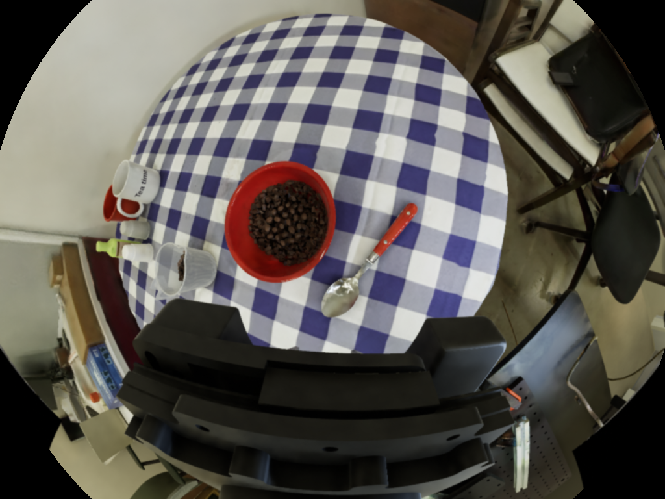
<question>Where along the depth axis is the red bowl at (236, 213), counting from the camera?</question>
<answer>33.1 cm</answer>
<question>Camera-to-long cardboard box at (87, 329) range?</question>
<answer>46.9 cm</answer>
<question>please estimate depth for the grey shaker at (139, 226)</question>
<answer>41.0 cm</answer>
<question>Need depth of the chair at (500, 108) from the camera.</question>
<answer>56.0 cm</answer>
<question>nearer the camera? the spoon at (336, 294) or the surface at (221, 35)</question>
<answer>The spoon at (336, 294)</answer>
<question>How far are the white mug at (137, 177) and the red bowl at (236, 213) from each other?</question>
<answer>28.9 cm</answer>
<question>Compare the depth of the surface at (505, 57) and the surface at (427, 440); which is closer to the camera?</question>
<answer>The surface at (427, 440)</answer>
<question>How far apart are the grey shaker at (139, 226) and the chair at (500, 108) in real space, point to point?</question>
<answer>108.3 cm</answer>
